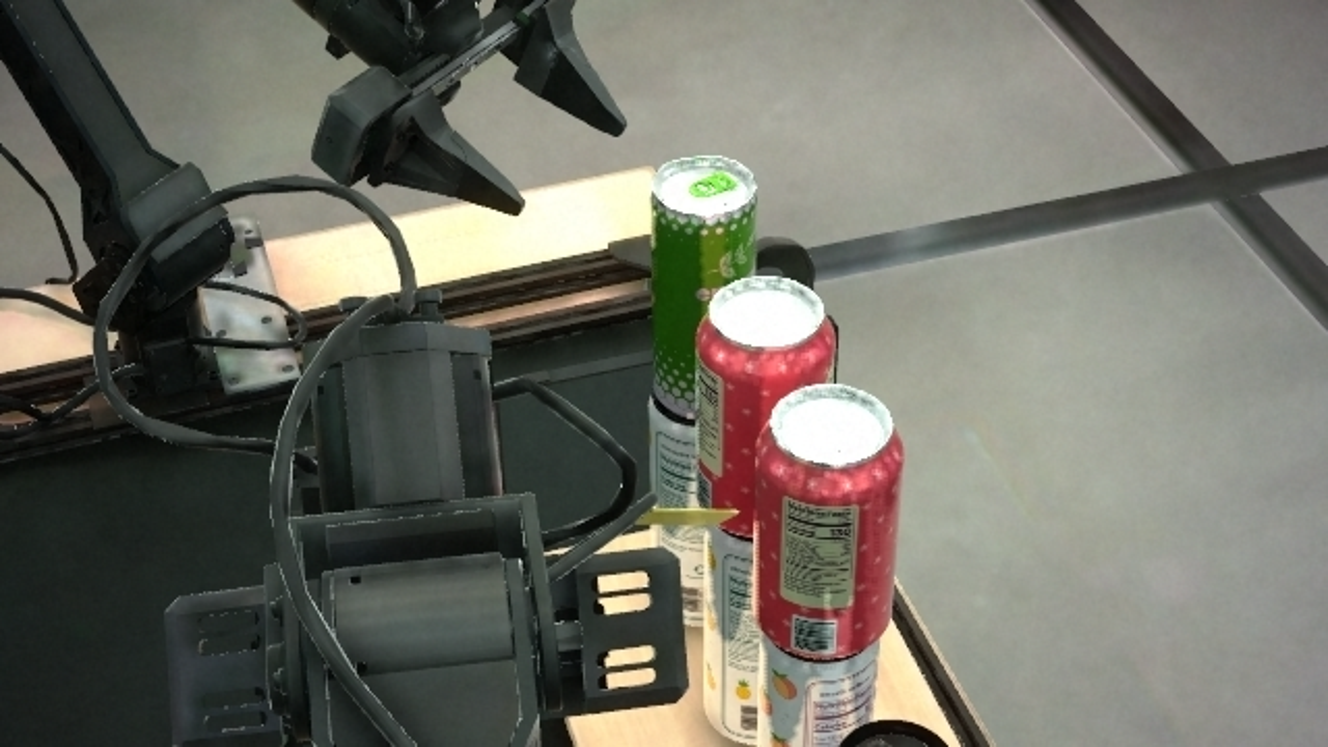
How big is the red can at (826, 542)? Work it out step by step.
Physical span ~ 12.8 cm
Opposite edges: (823, 657), (832, 383)
Span in pixels = sqrt((832 - 823)**2 + (657 - 383)**2) = 274 px
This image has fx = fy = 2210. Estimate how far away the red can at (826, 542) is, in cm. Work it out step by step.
Depth = focal length * physical span / span in pixels = 2210 * 12.8 / 274 = 103.2 cm
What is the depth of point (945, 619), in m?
2.49
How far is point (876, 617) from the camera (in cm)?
101.8
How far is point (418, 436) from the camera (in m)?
0.67
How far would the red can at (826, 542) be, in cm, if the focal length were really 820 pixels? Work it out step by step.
Depth = focal length * physical span / span in pixels = 820 * 12.8 / 274 = 38.3 cm
